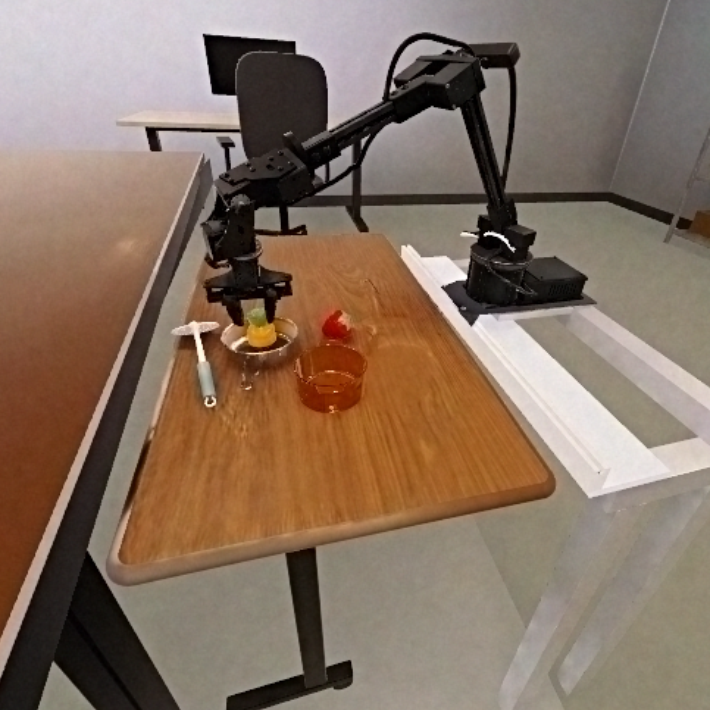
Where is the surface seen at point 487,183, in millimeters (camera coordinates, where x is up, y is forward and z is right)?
(243, 559, 186)

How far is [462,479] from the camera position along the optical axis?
1.294ft

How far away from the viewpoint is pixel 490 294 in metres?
0.642

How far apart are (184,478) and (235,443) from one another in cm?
5.5

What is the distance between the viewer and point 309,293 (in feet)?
2.359

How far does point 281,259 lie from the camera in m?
0.843

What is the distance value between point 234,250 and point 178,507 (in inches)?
9.73

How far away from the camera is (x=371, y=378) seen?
1.718ft

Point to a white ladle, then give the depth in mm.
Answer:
[208,385], 493 mm

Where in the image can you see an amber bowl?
(341, 388)

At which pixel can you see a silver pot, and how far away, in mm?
(252,360), 529 mm

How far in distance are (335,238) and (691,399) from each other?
0.733m

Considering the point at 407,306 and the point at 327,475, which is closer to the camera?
the point at 327,475

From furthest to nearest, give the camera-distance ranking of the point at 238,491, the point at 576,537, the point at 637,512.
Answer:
the point at 576,537 → the point at 637,512 → the point at 238,491

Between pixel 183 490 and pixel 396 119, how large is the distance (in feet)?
1.403

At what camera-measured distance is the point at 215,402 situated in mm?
483

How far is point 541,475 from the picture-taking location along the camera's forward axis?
39.6 cm

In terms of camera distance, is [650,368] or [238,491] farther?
[650,368]

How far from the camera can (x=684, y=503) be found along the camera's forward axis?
1.661 ft

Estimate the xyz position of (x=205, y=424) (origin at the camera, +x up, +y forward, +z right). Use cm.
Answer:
(-7.2, 46.3, -15.7)
